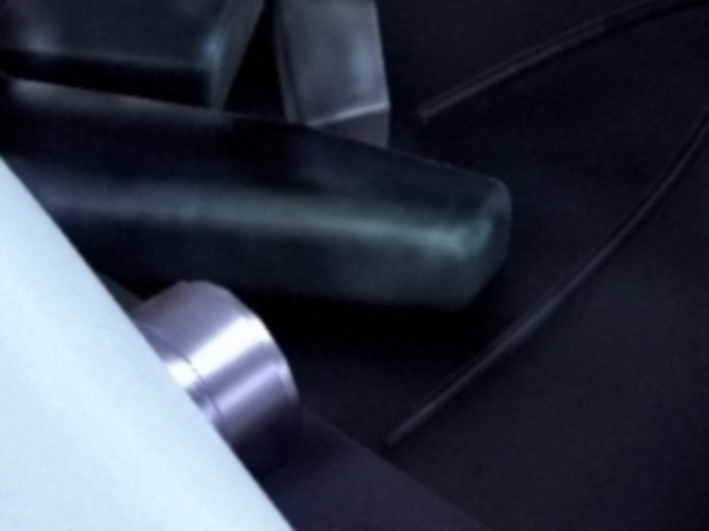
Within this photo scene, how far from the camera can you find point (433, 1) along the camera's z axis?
0.796 meters

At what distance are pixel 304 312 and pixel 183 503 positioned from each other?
216 millimetres

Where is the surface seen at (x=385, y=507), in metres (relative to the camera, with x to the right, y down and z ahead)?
(0.004, 0.031, 0.711)

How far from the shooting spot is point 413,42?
790 millimetres

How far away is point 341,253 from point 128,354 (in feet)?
0.658

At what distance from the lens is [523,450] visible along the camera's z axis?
2.417ft

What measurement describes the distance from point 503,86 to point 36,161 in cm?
7.0

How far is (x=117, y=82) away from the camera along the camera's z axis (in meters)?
0.762

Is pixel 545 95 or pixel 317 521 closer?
pixel 317 521

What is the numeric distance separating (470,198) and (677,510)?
52mm

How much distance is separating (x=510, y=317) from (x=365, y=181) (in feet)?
0.089

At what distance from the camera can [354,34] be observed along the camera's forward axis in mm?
774

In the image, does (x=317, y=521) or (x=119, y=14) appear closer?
(x=317, y=521)

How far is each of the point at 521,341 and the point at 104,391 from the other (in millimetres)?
218

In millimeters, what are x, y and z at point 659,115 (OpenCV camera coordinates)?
(43, -21, 782)

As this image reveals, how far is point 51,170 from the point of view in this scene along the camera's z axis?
0.747 meters

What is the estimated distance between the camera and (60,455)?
52.7cm

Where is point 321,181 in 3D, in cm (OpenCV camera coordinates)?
(-0.4, -1.1, 74.8)

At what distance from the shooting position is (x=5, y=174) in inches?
21.68

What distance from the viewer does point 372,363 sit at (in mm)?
746

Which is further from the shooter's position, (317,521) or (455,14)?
(455,14)
